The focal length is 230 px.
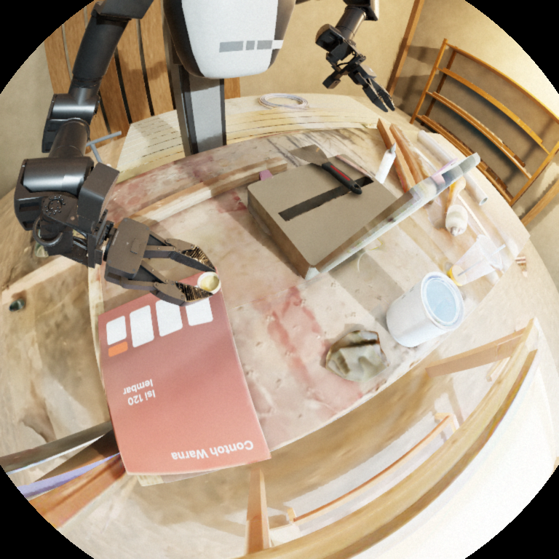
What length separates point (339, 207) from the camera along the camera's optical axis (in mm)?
470

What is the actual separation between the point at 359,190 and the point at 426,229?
0.866ft

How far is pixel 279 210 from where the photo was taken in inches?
17.64

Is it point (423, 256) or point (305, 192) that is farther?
point (423, 256)

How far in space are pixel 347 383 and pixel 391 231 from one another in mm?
397

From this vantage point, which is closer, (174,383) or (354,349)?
(174,383)

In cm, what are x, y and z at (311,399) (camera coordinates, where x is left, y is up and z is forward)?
(-5.3, -20.3, 35.2)

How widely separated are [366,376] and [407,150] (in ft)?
2.77

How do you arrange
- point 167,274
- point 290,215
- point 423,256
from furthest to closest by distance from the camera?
1. point 423,256
2. point 290,215
3. point 167,274

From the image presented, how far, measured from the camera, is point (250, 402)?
0.32m

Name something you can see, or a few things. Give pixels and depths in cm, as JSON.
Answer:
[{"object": "grey metal scraper", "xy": [306, 153], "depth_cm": 54.8}, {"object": "clear plastic cup", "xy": [480, 258], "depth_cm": 38.4}, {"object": "long pale tube", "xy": [441, 152], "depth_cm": 79.8}, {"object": "white paint can", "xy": [434, 292], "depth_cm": 39.4}, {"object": "round cap", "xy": [212, 279], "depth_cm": 37.2}, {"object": "red catalog book", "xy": [197, 367], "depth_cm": 33.8}]

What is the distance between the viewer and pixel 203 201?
1.746ft

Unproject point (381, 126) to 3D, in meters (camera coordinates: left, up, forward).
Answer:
(-0.459, 0.688, 0.808)

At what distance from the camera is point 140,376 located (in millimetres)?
316

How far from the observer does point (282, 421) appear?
0.33 m

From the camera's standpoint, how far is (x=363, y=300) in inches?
17.61

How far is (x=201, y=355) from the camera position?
1.141ft

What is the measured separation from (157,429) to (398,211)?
0.45 m
